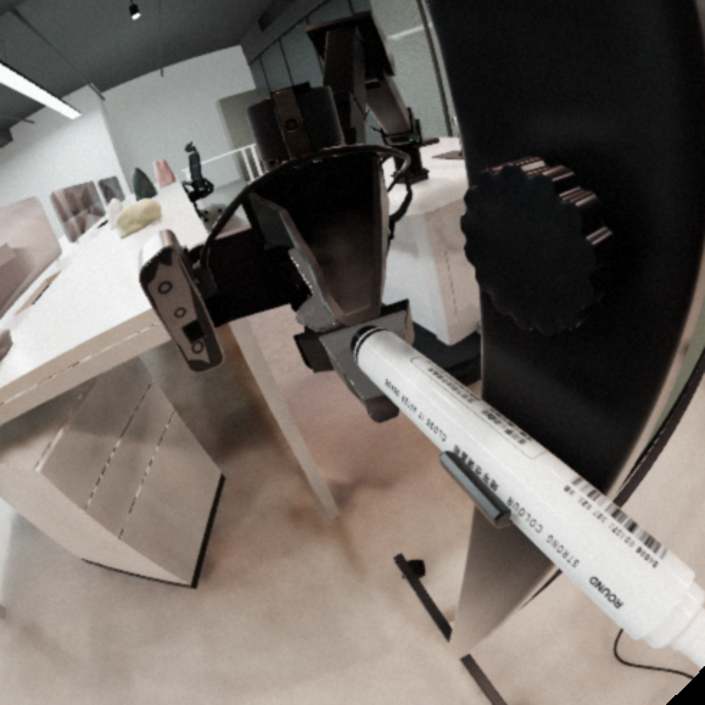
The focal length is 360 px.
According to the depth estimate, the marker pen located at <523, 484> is 6.0 centimetres from the camera.
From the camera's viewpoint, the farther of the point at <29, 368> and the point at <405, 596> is the point at <405, 596>.
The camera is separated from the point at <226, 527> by 94.2 centimetres.
